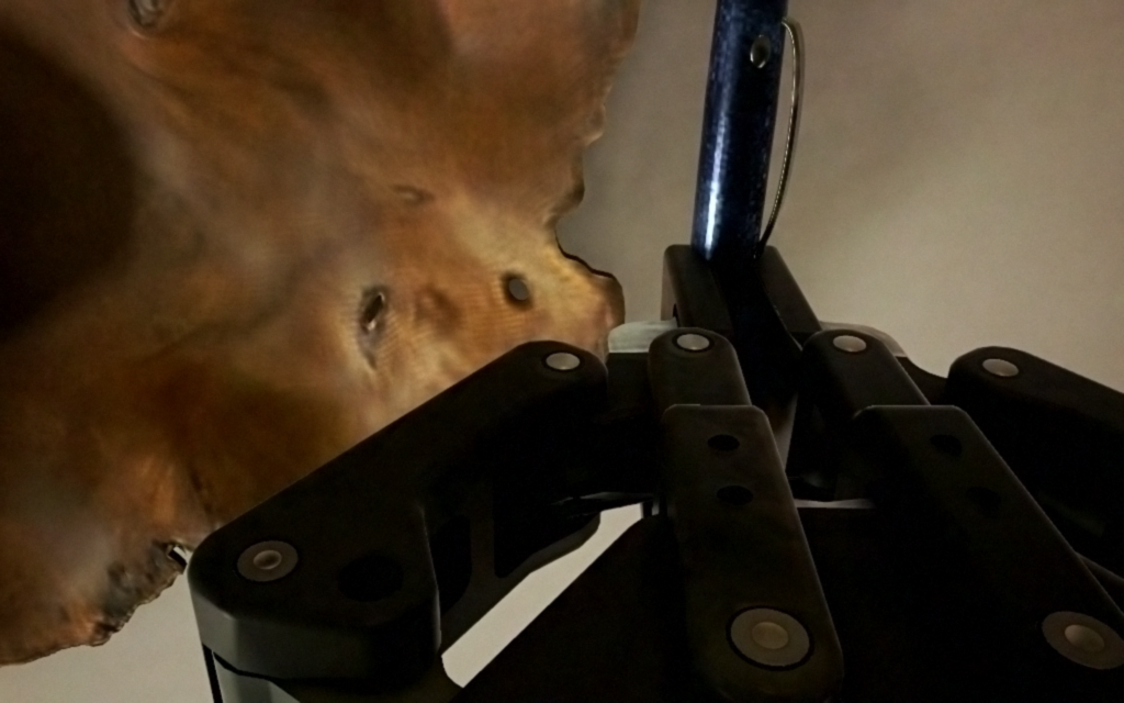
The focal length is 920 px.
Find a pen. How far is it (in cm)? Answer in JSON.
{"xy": [739, 220], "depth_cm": 15.2}
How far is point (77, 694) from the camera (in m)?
0.366
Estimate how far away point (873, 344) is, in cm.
12.5
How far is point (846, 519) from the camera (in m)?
0.096
